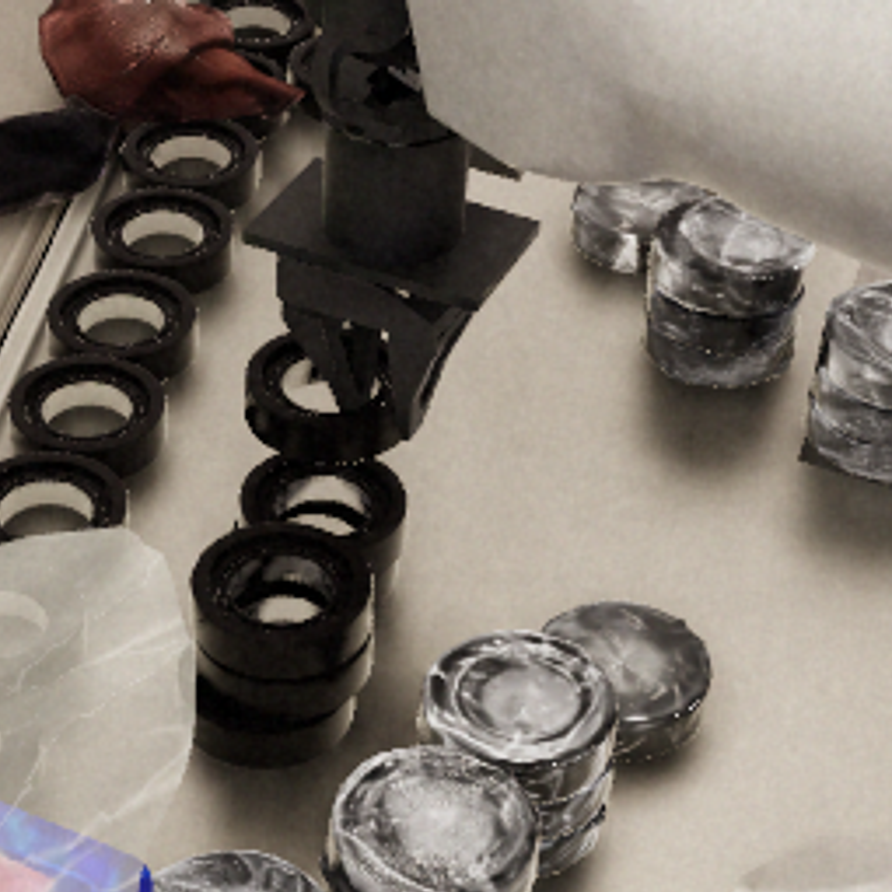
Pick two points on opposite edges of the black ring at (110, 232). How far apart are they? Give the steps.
Real size ≈ 7.1 cm
Edge pixels: (91, 243), (233, 243)
Apparent size = 233 − 91 = 142 px
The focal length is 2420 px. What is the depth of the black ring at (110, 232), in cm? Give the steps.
Distance = focal length × real size ÷ apparent size = 2420 × 7.1 ÷ 142 = 121.0 cm
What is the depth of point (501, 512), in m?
1.102
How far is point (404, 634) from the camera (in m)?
1.037
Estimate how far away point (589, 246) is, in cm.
125.6
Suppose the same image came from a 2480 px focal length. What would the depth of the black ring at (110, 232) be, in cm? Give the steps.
Distance = focal length × real size ÷ apparent size = 2480 × 7.1 ÷ 142 = 124.0 cm
